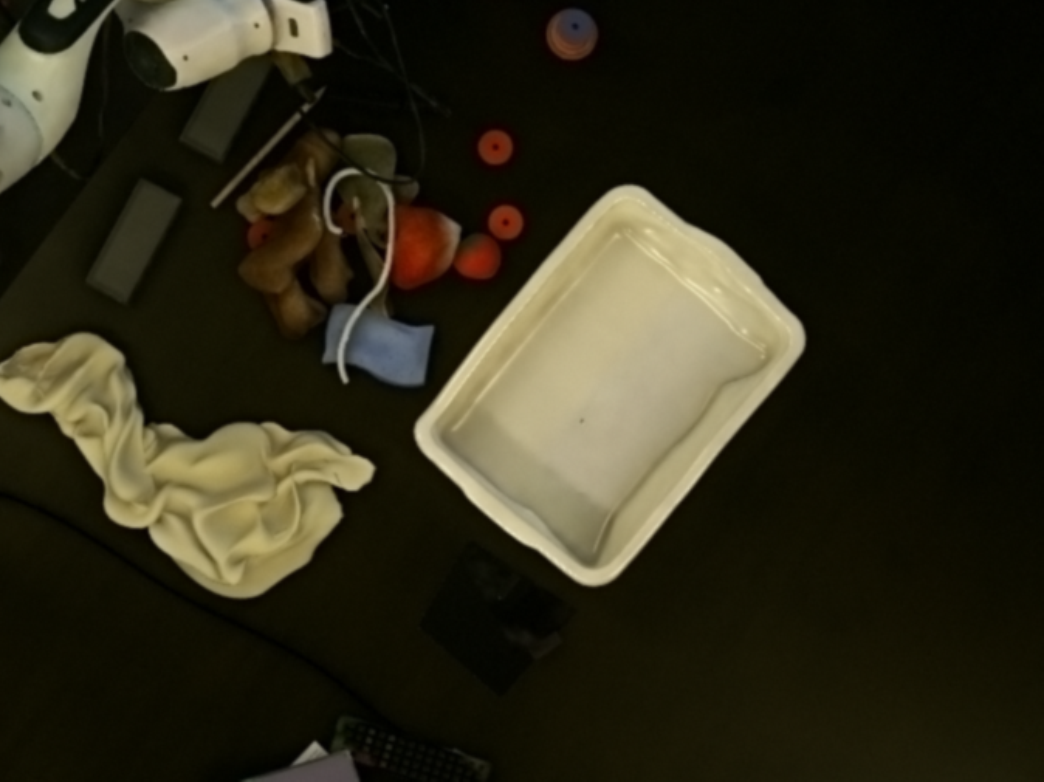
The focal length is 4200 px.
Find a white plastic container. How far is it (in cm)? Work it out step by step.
Position in the image: (604, 460)
Edge pixels: (495, 523), (726, 243)
Span in the image = √((726 - 495)² + (523 - 243)²) = 363 px
Physical span ≈ 37.9 cm
Depth = focal length · physical span / span in the image = 4200 · 37.9 / 363 = 438.5 cm
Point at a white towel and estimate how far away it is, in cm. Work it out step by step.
Position in the image: (209, 488)
Edge pixels: (23, 348), (318, 544)
Span in the image = √((318 - 23)² + (544 - 348)²) = 354 px
Physical span ≈ 37.6 cm
Depth = focal length · physical span / span in the image = 4200 · 37.6 / 354 = 446.1 cm
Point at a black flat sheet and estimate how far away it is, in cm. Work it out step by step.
Position in the image: (465, 631)
Edge pixels: (440, 588), (529, 647)
Span in the image = √((529 - 440)² + (647 - 588)²) = 107 px
Physical span ≈ 11.3 cm
Depth = focal length · physical span / span in the image = 4200 · 11.3 / 107 = 443.6 cm
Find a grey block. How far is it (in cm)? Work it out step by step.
Position in the image: (144, 220)
Edge pixels: (105, 294), (162, 188)
Span in the image = √((162 - 105)² + (294 - 188)²) = 120 px
Physical span ≈ 12.7 cm
Depth = focal length · physical span / span in the image = 4200 · 12.7 / 120 = 444.5 cm
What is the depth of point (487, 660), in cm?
443.0
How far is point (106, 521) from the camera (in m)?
4.44
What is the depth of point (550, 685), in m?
4.43
